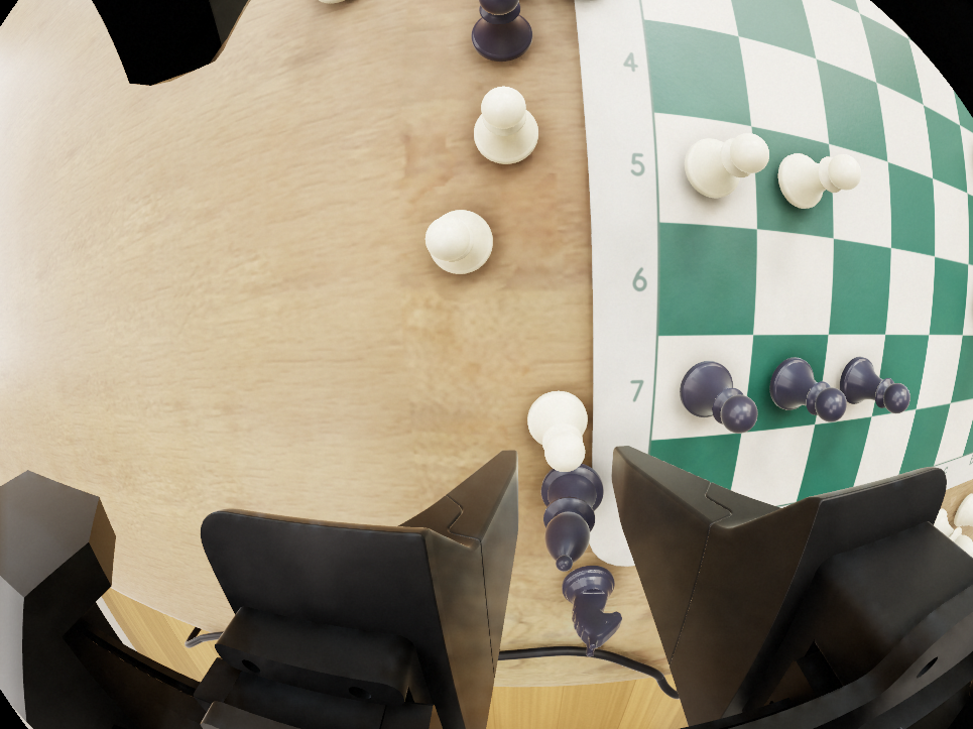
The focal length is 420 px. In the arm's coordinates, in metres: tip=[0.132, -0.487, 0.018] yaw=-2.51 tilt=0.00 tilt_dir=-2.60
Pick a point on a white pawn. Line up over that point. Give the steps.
White pawn: pixel (558, 431)
Going straight down, the gripper lands at: (563, 459)
Offset right in the picture ≈ -0.001 m
Offset up in the picture ≈ 0.004 m
Picture right, in the arm's axes = (cos(yaw), sin(yaw)) = (cos(-2.51), sin(-2.51)) = (-0.807, -0.590)
Picture up, in the arm's axes = (-sin(yaw), cos(yaw)) = (0.590, -0.807)
Move = offset right * picture right + offset up * picture up = -0.001 * (-0.807, -0.590) + 0.004 * (0.590, -0.807) = (0.003, -0.003) m
Goal = tip + move = (0.132, -0.487) + (0.003, -0.003) = (0.135, -0.490) m
Length of the move = sqrt(0.003^2 + (-0.003)^2) = 0.004 m
Lined up before the move (within 0.02 m)? 0.004 < 0.02, so yes
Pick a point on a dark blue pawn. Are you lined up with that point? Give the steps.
Dark blue pawn: pixel (709, 383)
Going straight down, the gripper lands at: (563, 459)
Offset right in the picture ≈ 0.051 m
Offset up in the picture ≈ 0.014 m
Picture right, in the arm's axes = (cos(yaw), sin(yaw)) = (cos(-2.51), sin(-2.51)) = (-0.807, -0.590)
Picture up, in the arm's axes = (-sin(yaw), cos(yaw)) = (0.590, -0.807)
Move = offset right * picture right + offset up * picture up = 0.051 * (-0.807, -0.590) + 0.014 * (0.590, -0.807) = (-0.033, -0.041) m
Goal = tip + move = (0.132, -0.487) + (-0.033, -0.041) = (0.099, -0.528) m
Length of the move = sqrt((-0.033)^2 + (-0.041)^2) = 0.053 m
Lined up (within 0.02 m)? 0.053 >= 0.02, so no
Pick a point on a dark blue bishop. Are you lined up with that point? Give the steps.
Dark blue bishop: pixel (576, 495)
Going straight down, the gripper lands at: (563, 459)
Offset right in the picture ≈ 0.006 m
Offset up in the picture ≈ -0.023 m
Picture right, in the arm's axes = (cos(yaw), sin(yaw)) = (cos(-2.51), sin(-2.51)) = (-0.807, -0.590)
Picture up, in the arm's axes = (-sin(yaw), cos(yaw)) = (0.590, -0.807)
Move = offset right * picture right + offset up * picture up = 0.006 * (-0.807, -0.590) + (-0.023) * (0.590, -0.807) = (-0.018, 0.015) m
Goal = tip + move = (0.132, -0.487) + (-0.018, 0.015) = (0.114, -0.472) m
Length of the move = sqrt((-0.018)^2 + 0.015^2) = 0.023 m
Lined up (within 0.02 m)? 0.023 >= 0.02, so no
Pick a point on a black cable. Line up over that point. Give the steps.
Black cable: pixel (518, 655)
Going straight down, the gripper lands at: (563, 459)
Offset right in the picture ≈ -0.014 m
Offset up in the picture ≈ -0.128 m
Picture right, in the arm's axes = (cos(yaw), sin(yaw)) = (cos(-2.51), sin(-2.51)) = (-0.807, -0.590)
Picture up, in the arm's axes = (-sin(yaw), cos(yaw)) = (0.590, -0.807)
Move = offset right * picture right + offset up * picture up = -0.014 * (-0.807, -0.590) + (-0.128) * (0.590, -0.807) = (-0.064, 0.112) m
Goal = tip + move = (0.132, -0.487) + (-0.064, 0.112) = (0.068, -0.375) m
Length of the move = sqrt((-0.064)^2 + 0.112^2) = 0.129 m
Lined up before the move (within 0.02 m)? 0.129 >= 0.02, so no
